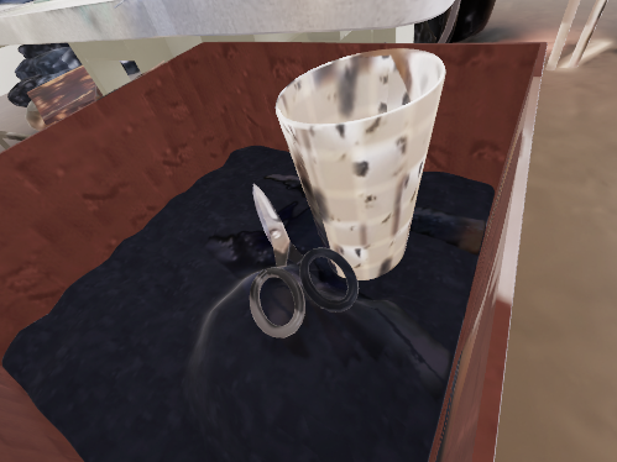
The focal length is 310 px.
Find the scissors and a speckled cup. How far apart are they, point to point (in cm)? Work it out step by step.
Scissors: at (278, 242), depth ≈ 21.7 cm
Speckled cup: at (366, 199), depth ≈ 17.7 cm
Offset in the image plane ≈ 6.2 cm
Depth offset = 21.7 − 17.7 = 4.0 cm
Distance = √(offset in the image plane² + depth offset²) = √(6.2² + 4.0²) = 7.4 cm
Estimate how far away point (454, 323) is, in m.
0.219
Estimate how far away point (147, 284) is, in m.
0.299
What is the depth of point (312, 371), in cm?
16.5
